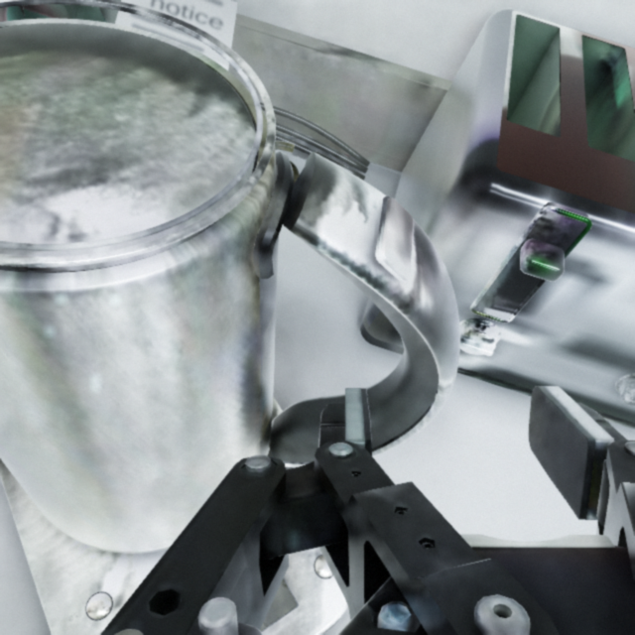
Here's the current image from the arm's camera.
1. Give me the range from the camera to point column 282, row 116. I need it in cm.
53.2 centimetres.
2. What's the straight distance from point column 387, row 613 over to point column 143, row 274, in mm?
approx 88 millimetres
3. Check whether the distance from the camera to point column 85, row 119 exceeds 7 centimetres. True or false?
true
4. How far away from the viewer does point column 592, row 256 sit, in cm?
Approximately 29.6 centimetres.
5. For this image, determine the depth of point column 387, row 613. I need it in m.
Looks like 0.078 metres.
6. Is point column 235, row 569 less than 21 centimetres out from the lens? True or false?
true
